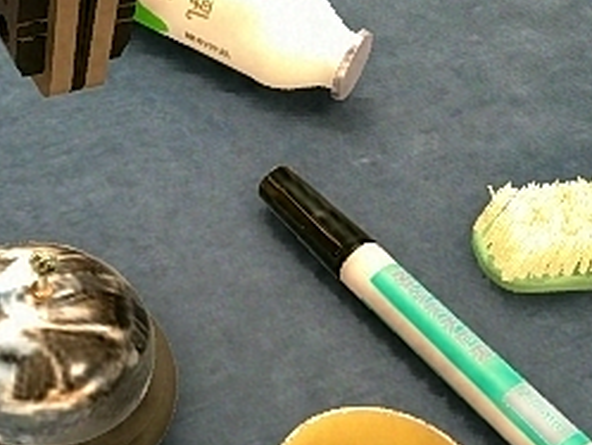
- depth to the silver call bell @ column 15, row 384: 34.9 cm
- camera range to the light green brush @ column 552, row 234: 44.1 cm
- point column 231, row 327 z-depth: 42.1 cm
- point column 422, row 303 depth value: 42.1 cm
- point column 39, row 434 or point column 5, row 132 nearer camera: Point column 39, row 434
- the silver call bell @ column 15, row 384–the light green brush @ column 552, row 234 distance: 18.3 cm
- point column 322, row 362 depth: 41.8 cm
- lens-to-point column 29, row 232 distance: 43.2 cm
